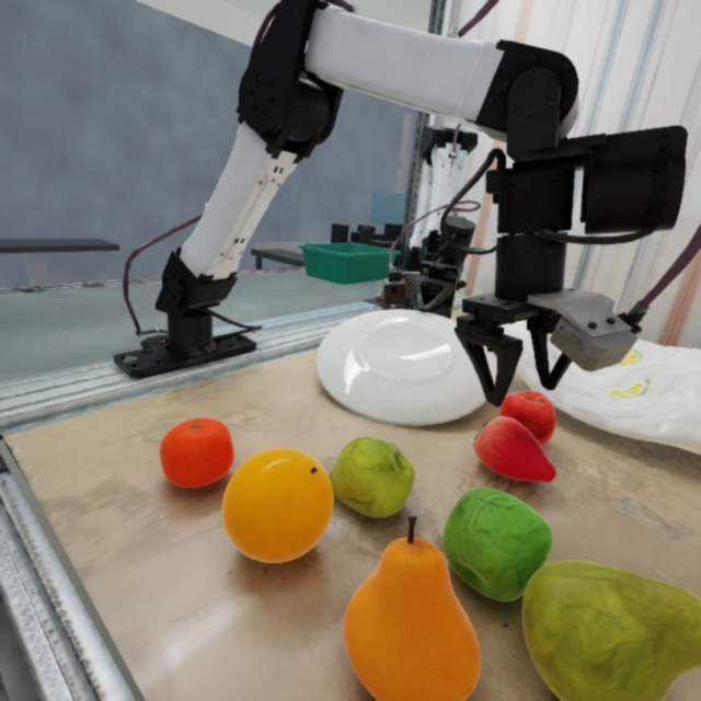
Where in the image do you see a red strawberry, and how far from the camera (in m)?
(512,443), 0.389 m

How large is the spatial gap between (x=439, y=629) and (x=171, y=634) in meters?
0.16

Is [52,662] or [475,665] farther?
[52,662]

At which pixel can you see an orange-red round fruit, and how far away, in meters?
[192,454], 0.328 meters

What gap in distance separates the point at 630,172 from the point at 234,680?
0.41 meters

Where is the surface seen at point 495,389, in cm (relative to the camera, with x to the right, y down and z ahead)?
(13.5, 3.6, 37.9)

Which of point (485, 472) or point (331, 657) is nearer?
point (331, 657)

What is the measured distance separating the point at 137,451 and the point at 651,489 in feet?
1.68

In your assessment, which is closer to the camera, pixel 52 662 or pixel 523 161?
pixel 52 662

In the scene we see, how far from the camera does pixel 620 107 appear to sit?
0.95 meters

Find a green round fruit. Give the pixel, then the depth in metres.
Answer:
(509,537), 0.256 metres

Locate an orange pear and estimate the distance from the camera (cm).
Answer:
[410,612], 19.4 cm

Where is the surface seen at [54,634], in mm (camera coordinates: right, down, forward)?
(-184, 176, 253)

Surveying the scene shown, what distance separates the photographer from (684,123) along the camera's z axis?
88.6 centimetres

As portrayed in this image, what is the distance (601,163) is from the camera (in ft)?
1.01

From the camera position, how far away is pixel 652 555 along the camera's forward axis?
0.33 metres

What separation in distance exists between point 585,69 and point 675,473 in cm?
99.7

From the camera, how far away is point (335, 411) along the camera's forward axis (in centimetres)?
50.2

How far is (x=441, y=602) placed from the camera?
19.6cm

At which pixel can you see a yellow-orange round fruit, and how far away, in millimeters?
[285,512], 255 millimeters

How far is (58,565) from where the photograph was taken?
287 mm

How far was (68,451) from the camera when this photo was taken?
1.256 feet

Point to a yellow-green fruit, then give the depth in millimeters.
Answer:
(365, 475), 319 millimeters
